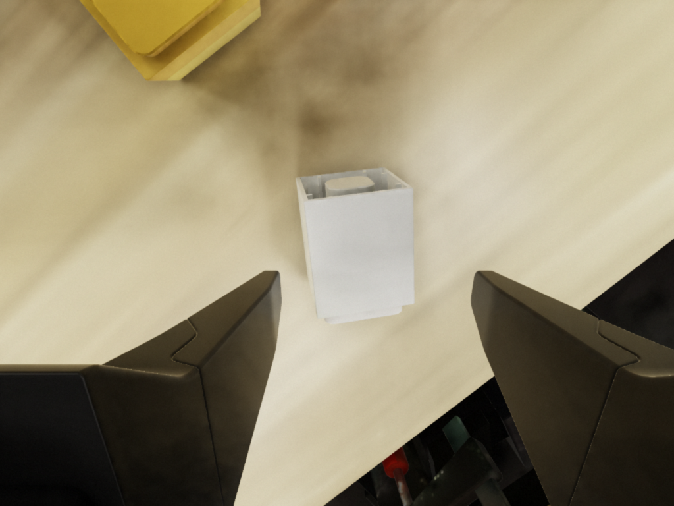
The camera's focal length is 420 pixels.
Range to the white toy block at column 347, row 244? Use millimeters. 123
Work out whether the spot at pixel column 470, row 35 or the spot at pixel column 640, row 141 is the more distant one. spot at pixel column 640, row 141
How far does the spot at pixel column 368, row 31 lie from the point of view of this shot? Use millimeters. 132
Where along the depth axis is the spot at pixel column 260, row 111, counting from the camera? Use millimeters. 136
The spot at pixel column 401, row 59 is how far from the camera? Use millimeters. 137
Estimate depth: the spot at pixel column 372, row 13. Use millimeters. 130
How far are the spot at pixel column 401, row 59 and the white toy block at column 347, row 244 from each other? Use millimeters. 65
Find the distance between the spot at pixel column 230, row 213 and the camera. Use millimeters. 147
